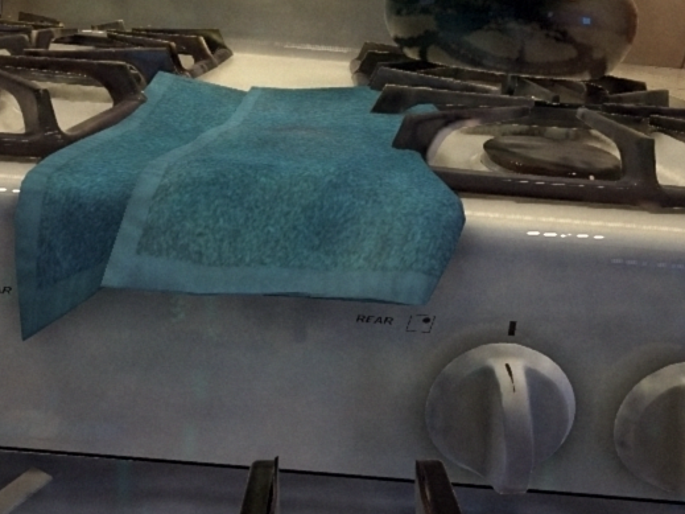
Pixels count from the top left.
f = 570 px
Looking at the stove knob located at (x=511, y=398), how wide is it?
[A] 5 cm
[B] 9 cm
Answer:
A
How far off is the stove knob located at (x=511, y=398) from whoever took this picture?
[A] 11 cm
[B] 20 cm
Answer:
B
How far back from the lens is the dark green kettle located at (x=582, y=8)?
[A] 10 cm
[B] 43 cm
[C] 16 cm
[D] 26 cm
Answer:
B
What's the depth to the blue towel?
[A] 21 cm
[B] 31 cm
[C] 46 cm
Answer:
A
